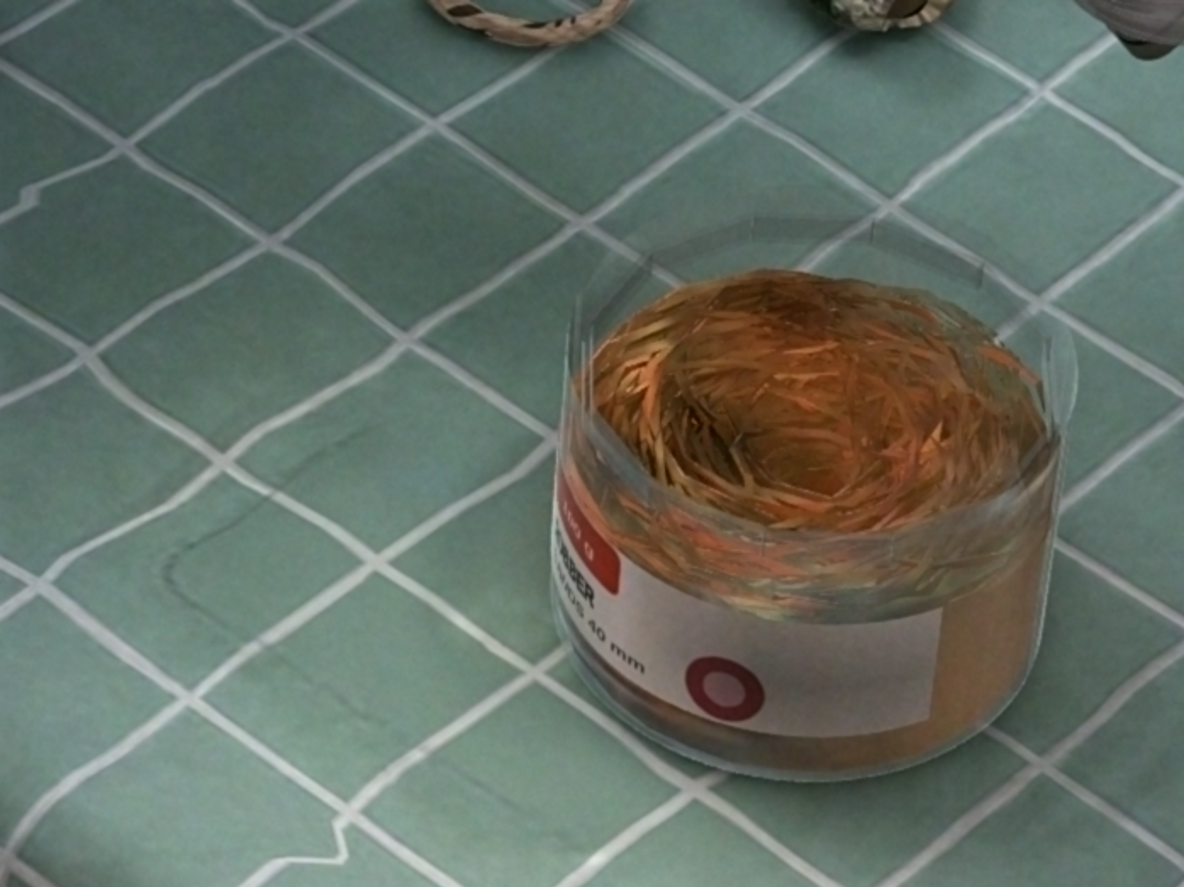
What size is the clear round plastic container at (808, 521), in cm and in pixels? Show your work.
Real span ~ 10.7 cm
Edge pixels: (762, 776), (846, 188)
Span in pixels = sqrt((846 - 762)**2 + (776 - 188)**2) = 594 px
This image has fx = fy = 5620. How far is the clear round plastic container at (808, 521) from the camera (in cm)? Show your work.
Distance = focal length * real span / span in pixels = 5620 * 10.7 / 594 = 101.2 cm
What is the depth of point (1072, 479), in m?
1.031
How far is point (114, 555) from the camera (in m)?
0.996
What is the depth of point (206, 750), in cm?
96.4
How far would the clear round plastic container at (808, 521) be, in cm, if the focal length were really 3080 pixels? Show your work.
Distance = focal length * real span / span in pixels = 3080 * 10.7 / 594 = 55.5 cm
